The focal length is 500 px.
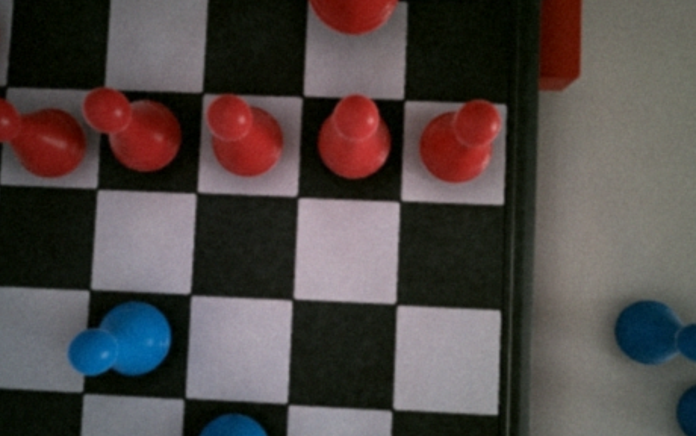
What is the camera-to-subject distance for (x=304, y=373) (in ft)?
0.33

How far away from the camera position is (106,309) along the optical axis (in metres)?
0.10

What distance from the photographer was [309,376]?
0.333 ft

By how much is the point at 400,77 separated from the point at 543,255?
0.179ft

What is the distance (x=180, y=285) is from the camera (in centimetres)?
10.3

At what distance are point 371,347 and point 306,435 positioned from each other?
0.074 ft

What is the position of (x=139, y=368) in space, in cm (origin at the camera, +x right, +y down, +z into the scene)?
(-4.2, 3.1, 9.8)

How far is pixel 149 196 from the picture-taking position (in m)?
0.10

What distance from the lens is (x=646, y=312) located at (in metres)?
0.12

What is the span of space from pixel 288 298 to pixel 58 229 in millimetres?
52

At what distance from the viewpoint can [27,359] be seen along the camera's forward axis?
3.99 inches

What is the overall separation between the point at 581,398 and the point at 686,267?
40mm

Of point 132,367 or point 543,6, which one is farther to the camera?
point 543,6

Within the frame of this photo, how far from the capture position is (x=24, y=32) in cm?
10.9

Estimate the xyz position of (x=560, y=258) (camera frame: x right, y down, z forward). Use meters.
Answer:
(0.051, 0.010, 0.121)
